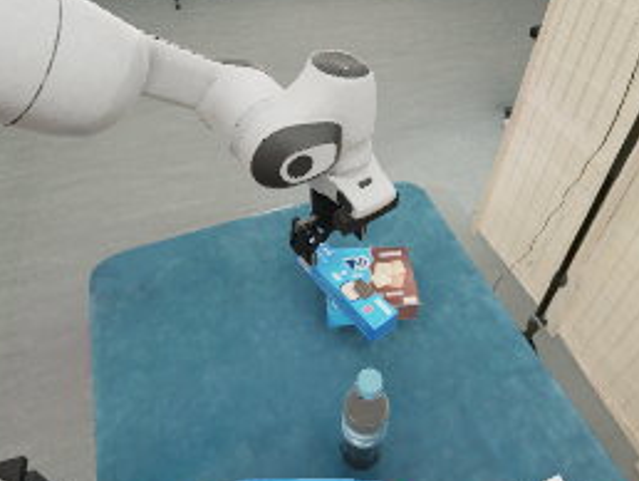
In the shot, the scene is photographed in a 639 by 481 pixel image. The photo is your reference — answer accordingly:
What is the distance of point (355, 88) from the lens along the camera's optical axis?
21.03 inches

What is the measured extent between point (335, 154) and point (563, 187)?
3.682ft

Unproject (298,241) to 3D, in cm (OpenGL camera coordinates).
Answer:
(-2.3, 0.5, -72.1)

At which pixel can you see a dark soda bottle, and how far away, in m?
(365,447), 0.700 m

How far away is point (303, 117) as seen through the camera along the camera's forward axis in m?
0.53

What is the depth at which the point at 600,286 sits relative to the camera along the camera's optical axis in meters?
1.40

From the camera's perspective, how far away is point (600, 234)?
1343 millimetres

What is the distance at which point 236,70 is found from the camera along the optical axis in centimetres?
57.9

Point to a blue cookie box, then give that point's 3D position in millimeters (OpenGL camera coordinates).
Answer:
(362, 316), at (79, -115, -842)

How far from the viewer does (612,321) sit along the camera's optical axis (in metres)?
1.39

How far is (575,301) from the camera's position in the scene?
153.7cm

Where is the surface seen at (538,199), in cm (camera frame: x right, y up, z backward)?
(71.9, 14.2, -155.8)

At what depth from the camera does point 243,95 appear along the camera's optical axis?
557 mm

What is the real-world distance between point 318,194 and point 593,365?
1.29 meters
